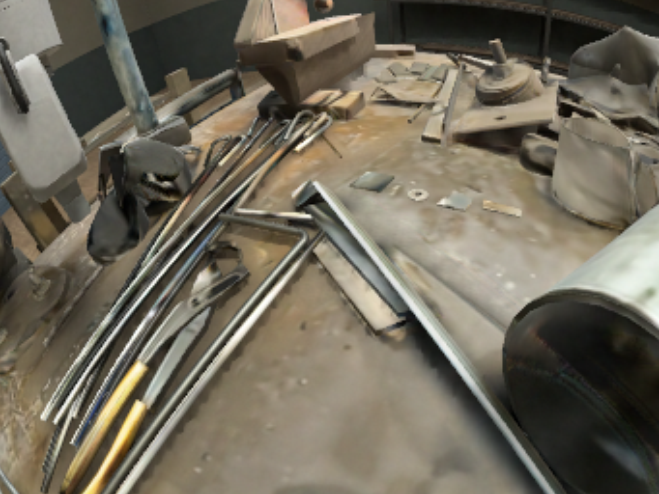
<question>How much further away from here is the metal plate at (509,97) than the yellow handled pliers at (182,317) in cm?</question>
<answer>Close to 13.9 centimetres.</answer>
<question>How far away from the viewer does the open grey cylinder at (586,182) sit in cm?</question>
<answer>That's 24.6 centimetres.</answer>
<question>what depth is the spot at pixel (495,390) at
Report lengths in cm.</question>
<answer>Looks like 16.8 centimetres.</answer>
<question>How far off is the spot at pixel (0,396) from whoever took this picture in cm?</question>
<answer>That's 20.7 centimetres.</answer>
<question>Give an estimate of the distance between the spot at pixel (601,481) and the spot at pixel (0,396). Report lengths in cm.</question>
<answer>It comes to 45.5 centimetres.</answer>
